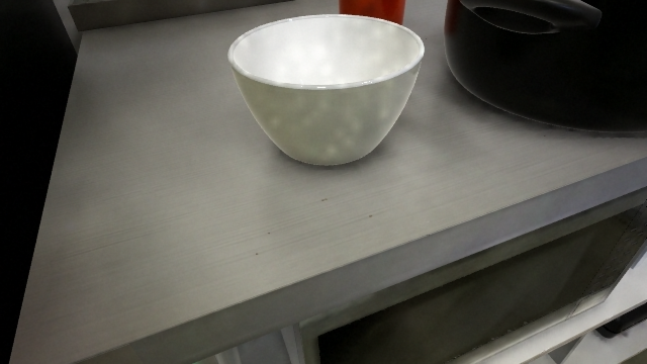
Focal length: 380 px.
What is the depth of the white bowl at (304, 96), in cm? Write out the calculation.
Actual size: about 10.7 cm
Edge pixels: (239, 89), (412, 89)
Apparent size = 412 - 239 = 173 px
Distance from the camera = focal length * actual size / apparent size = 380 * 10.7 / 173 = 23.5 cm
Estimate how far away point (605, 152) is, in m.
0.283
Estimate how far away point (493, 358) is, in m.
0.579
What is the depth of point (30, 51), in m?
0.534
